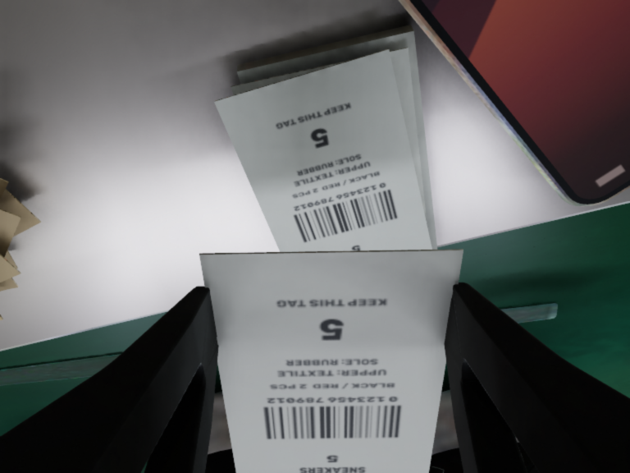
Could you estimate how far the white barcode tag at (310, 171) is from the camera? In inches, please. 6.7 inches
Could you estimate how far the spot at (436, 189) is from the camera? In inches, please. 7.5 inches
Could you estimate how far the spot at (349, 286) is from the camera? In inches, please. 4.3 inches
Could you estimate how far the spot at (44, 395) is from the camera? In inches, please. 10.8 inches
